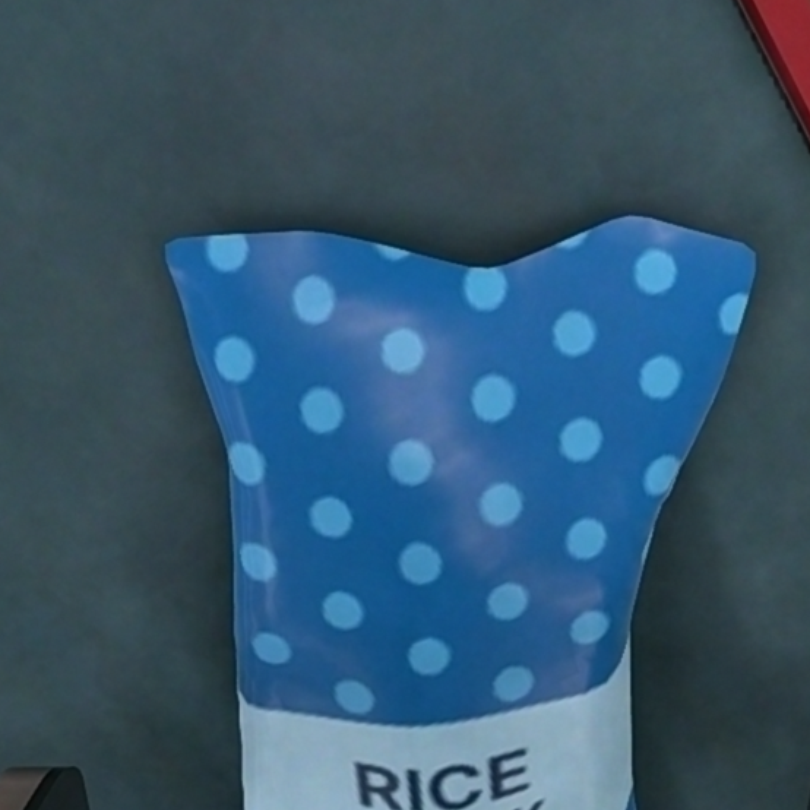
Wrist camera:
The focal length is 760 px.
Operator: What's the approach-axis offset to the point at (x=746, y=527) from the fingertips? A rough figure will do.
Robot: 1 cm.
Operator: How far off are the gripper fingertips from the point at (x=657, y=807)?
[1] 2 cm [2] 4 cm
Robot: [2] 4 cm
Operator: Should the hand be moved left or right to match up with the point at (x=746, y=527)?
[1] right [2] left
Robot: [1] right
